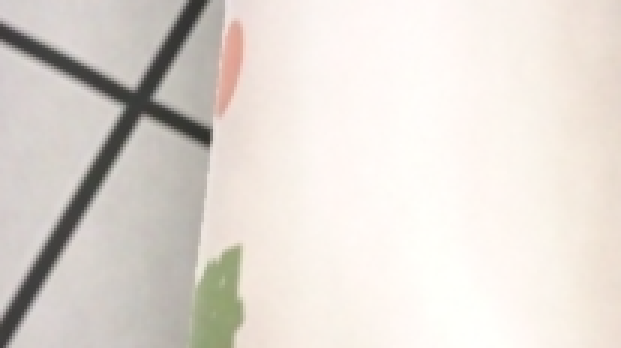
How far off is the surface at column 253, row 271 from whoever took this picture? Answer in millimetres. Number only.
163
Report the depth value at the surface at column 418, row 22. Answer in millimetres. Number only.
164
From the viewpoint of this shot, is the surface at column 472, row 7 under 90 mm away?
no
Along the viewing direction, how far away is the surface at column 274, row 232? Answer in millimetres. Number only.
163
Tell me the distance from the camera to the surface at column 208, row 64. Answer in millimetres. Number only.
226
Is the separation between the surface at column 160, row 154 and the camera under 400 mm?
yes
Find the depth of the surface at column 142, row 67. Answer in millimetres. Number only.
226
